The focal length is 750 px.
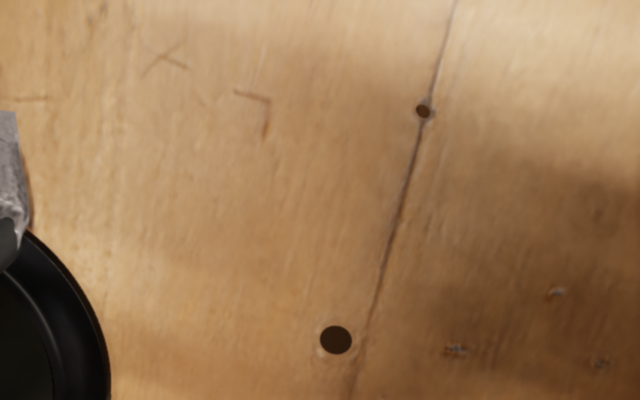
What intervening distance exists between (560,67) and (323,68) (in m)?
0.06

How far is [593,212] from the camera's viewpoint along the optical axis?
0.18 meters

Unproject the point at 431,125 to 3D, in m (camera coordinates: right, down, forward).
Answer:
(0.028, -0.018, 0.186)

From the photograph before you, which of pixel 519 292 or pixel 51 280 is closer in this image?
pixel 519 292

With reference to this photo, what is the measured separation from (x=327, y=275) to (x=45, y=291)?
0.09 m

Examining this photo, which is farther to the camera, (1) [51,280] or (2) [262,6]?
(1) [51,280]

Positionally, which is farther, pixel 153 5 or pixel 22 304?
pixel 22 304

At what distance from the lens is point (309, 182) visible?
198 mm

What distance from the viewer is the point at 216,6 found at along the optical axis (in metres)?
0.19

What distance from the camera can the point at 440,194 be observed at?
7.53 inches

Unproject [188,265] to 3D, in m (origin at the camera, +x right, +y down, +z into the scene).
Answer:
(-0.037, 0.019, 0.214)

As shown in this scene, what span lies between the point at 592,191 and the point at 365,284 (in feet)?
0.21

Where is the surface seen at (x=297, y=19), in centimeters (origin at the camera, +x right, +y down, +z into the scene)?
(-0.6, -4.5, 18.6)

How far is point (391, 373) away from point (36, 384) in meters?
0.10

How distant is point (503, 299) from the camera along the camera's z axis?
196 millimetres

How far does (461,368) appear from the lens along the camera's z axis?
0.670 ft

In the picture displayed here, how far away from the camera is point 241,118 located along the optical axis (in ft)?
0.65

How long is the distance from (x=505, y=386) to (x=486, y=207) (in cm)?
5.1

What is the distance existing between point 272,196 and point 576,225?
0.08m

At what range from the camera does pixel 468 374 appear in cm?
20.4

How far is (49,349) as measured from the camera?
223 mm
